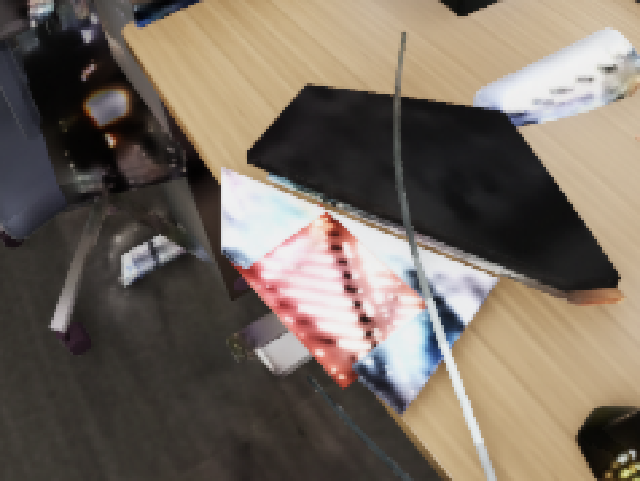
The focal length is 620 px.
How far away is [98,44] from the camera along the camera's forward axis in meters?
1.134

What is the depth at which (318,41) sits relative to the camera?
0.725 m

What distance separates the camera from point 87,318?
1366mm

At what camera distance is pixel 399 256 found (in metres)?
0.520

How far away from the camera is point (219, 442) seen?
1178 mm

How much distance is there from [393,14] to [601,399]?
53.2cm

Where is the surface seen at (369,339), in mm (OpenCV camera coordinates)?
(38, 77, 476)

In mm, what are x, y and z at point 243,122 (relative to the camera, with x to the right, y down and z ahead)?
(-83, -125, 651)

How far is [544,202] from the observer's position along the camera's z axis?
51.3cm

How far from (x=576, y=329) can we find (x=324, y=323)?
0.682 feet

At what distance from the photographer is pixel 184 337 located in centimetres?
132.2

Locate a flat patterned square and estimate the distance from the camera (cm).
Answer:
(348, 280), 50.9 cm

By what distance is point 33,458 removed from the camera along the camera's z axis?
3.842 feet

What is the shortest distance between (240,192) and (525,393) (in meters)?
0.311

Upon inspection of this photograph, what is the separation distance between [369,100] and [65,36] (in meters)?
0.852
